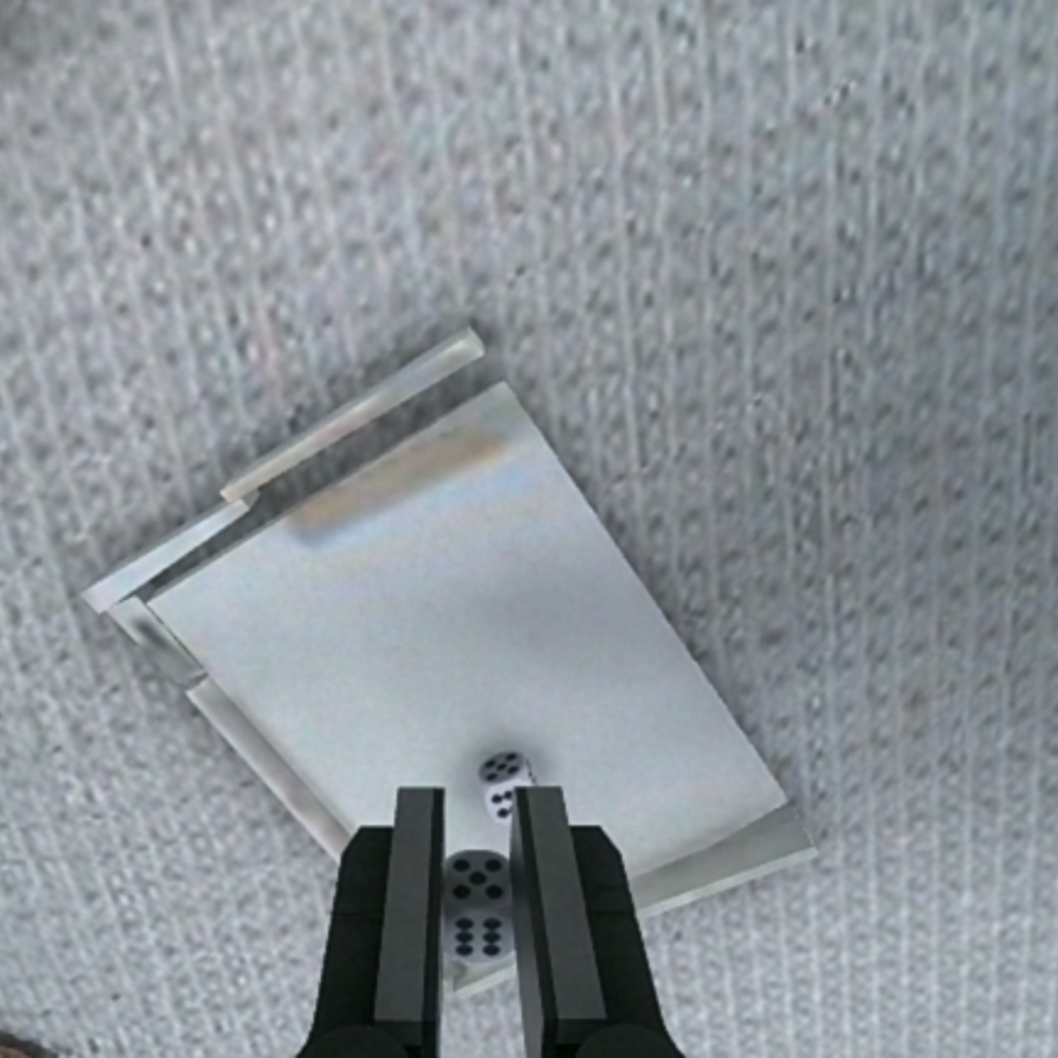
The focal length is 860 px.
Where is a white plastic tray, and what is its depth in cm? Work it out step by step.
Location: (363, 662)
Edge pixels: (296, 819), (643, 586)
Size in the image = √((643 - 296)² + (819 - 586)²) = 418 px
Physical size ≈ 9.8 cm
Distance from the camera = focal length · physical size / size in the image = 860 · 9.8 / 418 = 20.2 cm
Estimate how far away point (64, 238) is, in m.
0.17
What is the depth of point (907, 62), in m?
0.15
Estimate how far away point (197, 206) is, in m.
0.16
